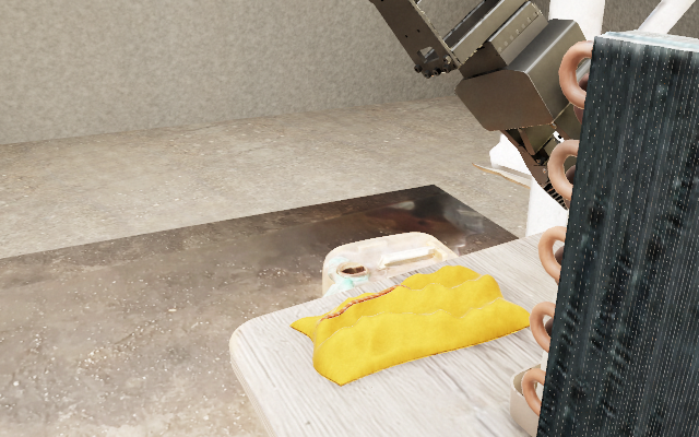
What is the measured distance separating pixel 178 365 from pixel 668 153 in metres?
1.443

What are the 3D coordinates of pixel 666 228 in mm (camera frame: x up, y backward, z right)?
(-4, -241, 125)

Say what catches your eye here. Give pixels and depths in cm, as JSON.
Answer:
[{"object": "yellow cloth", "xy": [461, 296], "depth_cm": 46.1}]

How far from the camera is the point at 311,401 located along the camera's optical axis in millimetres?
392

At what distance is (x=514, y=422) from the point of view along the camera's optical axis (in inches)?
14.62

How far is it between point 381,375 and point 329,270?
784mm

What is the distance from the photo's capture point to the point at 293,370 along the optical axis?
420mm

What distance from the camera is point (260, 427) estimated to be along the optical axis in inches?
52.05

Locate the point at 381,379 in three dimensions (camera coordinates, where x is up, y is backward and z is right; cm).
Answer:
(-10.8, -40.9, 2.2)

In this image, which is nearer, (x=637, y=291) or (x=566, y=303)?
(x=637, y=291)

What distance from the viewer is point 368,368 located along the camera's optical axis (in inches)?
16.16

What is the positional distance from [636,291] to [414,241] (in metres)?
1.062

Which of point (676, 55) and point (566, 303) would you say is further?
point (566, 303)

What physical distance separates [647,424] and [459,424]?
0.123m

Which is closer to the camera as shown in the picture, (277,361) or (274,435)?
(274,435)

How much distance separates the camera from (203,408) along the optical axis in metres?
1.376

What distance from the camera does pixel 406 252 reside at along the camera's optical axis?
1.233 m

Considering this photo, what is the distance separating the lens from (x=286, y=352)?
0.438 meters
